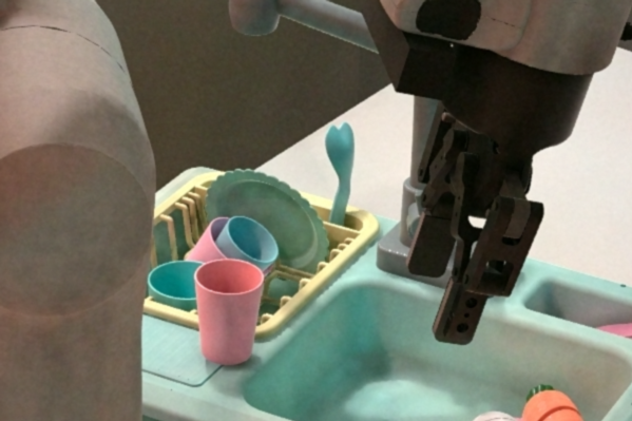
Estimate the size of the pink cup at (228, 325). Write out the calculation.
True span ≈ 6.4 cm
Edges: (228, 258), (228, 364)
Span in the image = 364 - 258 = 106 px
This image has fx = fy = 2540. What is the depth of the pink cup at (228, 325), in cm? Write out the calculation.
Depth = focal length · true span / span in the image = 2540 · 6.4 / 106 = 153.4 cm
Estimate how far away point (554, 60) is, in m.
1.287
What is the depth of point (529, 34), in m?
1.280
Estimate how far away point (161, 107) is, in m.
2.784
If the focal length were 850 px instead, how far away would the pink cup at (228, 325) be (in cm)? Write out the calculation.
Depth = focal length · true span / span in the image = 850 · 6.4 / 106 = 51.3 cm
